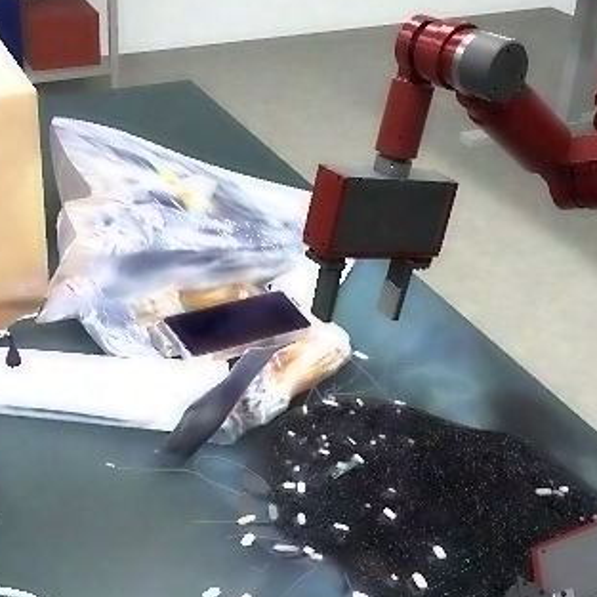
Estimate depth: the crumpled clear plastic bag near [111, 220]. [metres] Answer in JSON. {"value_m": 1.265}
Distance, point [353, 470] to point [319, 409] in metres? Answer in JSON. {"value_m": 0.109}
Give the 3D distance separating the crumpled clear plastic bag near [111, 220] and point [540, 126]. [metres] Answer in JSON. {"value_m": 0.508}
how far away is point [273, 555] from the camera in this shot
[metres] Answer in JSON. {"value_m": 0.996}
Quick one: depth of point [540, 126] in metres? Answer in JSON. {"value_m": 1.074}
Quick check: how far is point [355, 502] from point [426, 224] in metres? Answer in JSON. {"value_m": 0.289}
